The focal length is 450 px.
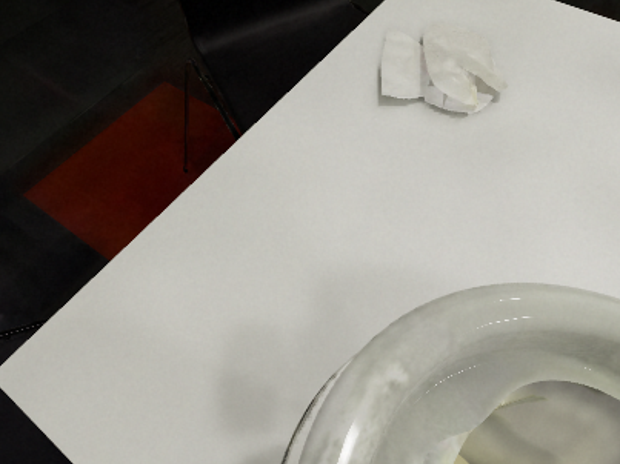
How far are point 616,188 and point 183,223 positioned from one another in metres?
0.422

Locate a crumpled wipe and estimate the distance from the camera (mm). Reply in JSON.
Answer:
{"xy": [466, 62], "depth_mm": 518}

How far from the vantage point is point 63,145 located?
1.374 meters

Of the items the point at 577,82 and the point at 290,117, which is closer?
the point at 290,117

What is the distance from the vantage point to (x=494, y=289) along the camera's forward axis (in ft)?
0.316

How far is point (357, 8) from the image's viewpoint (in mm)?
1062

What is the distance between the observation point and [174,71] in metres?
1.575

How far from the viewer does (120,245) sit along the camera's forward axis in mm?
1207

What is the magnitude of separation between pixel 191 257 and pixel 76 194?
1.070m

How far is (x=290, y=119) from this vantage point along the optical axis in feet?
1.617

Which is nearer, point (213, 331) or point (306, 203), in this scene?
point (213, 331)

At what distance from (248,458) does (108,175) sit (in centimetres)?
120.0

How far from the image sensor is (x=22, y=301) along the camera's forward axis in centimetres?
110.7

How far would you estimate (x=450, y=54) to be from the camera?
52.2 centimetres

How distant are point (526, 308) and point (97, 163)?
1454mm

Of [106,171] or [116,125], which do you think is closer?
[106,171]

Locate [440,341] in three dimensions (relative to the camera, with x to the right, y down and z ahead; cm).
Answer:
(2.4, 2.1, 8.8)

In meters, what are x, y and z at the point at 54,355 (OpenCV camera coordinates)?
(-0.205, 0.099, 0.347)
